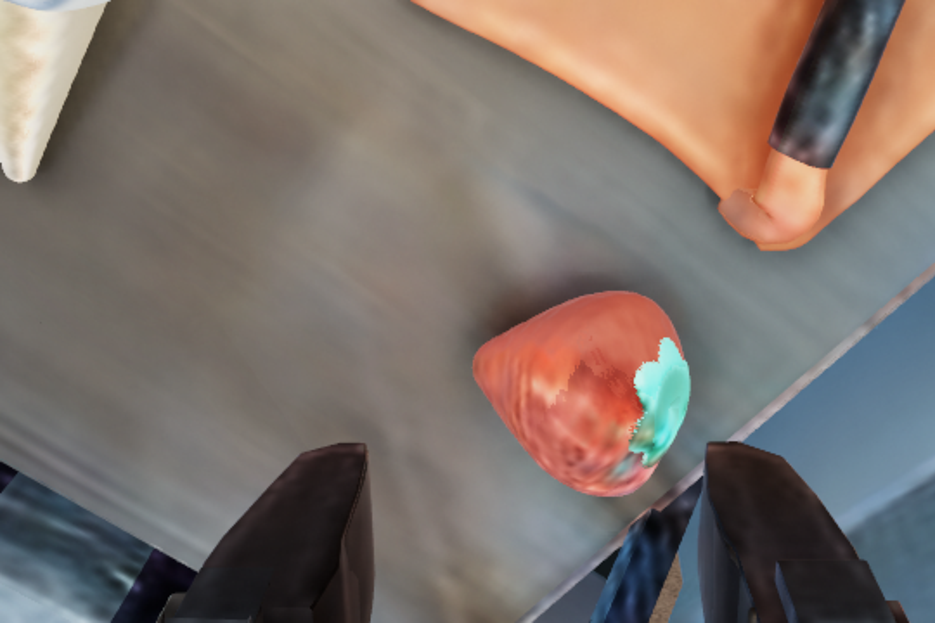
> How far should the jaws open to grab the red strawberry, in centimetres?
3.8 centimetres
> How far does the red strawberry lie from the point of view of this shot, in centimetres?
19.3 centimetres
